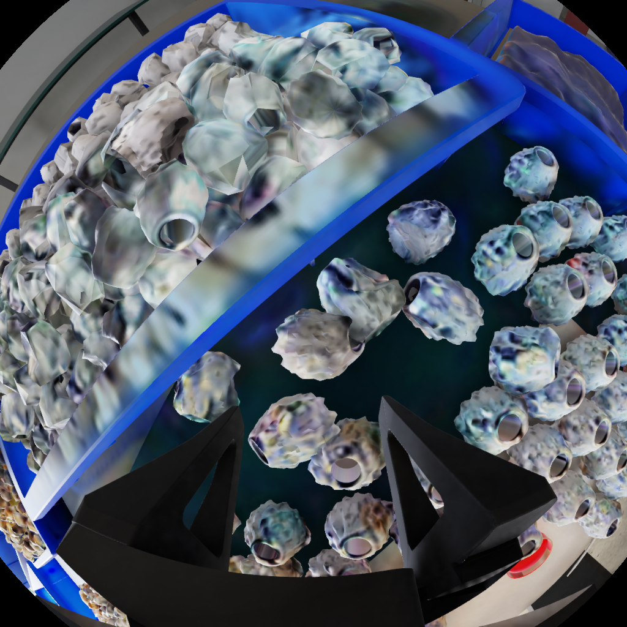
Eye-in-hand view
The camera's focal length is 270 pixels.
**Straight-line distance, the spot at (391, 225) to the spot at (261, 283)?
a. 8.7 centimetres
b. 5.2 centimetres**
a.

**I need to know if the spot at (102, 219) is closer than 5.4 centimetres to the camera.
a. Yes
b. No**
b.

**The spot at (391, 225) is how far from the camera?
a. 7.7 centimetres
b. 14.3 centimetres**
b.

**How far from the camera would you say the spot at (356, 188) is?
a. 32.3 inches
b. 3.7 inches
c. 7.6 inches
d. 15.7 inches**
b.

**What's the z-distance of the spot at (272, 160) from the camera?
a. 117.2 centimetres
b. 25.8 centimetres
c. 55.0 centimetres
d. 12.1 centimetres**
d.

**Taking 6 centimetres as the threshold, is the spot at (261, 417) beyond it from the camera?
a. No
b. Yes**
b.

